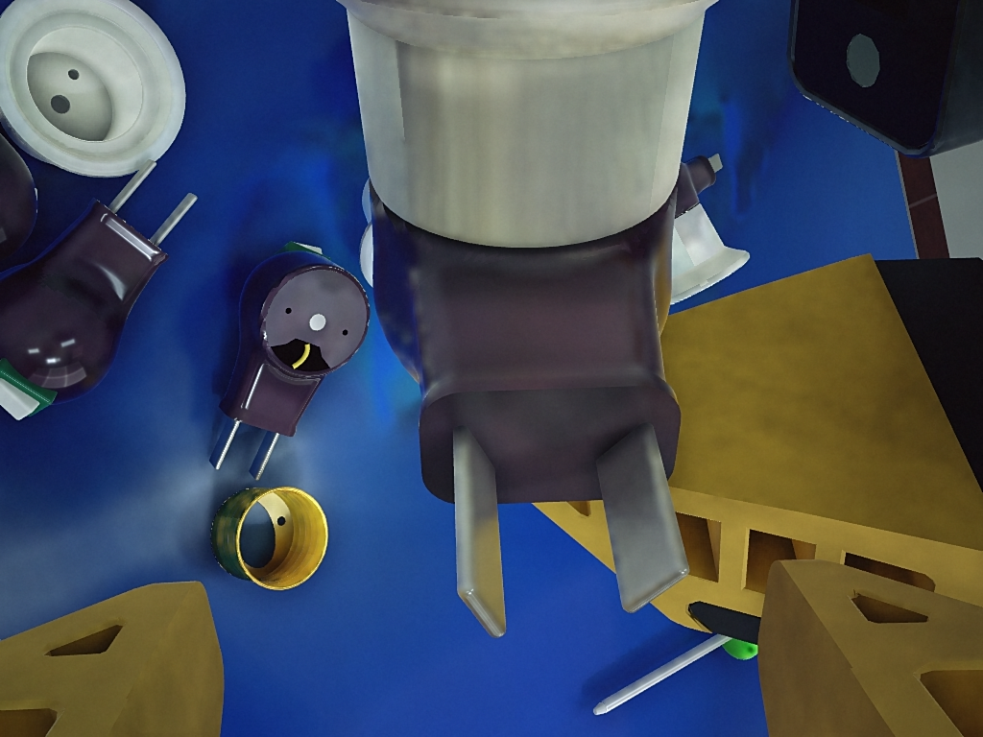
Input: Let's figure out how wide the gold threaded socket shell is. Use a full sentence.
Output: The gold threaded socket shell has a width of 34 mm.
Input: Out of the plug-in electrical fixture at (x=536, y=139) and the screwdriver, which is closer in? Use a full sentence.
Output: Measured from the camera, the closer of the plug-in electrical fixture at (x=536, y=139) and the screwdriver is the plug-in electrical fixture.
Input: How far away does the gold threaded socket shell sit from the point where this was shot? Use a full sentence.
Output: Along the camera's viewing axis, the gold threaded socket shell is 318 mm out.
